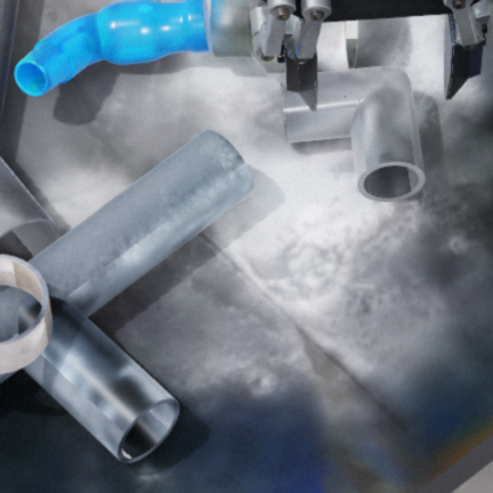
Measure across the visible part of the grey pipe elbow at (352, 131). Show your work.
True size: about 5.3 cm
Edge pixels: (346, 69), (358, 190)
Size in the image = sqrt((358 - 346)^2 + (190 - 69)^2) = 122 px
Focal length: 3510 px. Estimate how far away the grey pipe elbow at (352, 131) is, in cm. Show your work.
Depth = focal length * true size / size in the image = 3510 * 5.3 / 122 = 152.5 cm
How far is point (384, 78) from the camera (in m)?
1.447
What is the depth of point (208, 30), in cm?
147.7
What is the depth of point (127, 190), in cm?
141.4
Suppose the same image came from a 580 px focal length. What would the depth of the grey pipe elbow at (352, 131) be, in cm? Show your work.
Depth = focal length * true size / size in the image = 580 * 5.3 / 122 = 25.2 cm
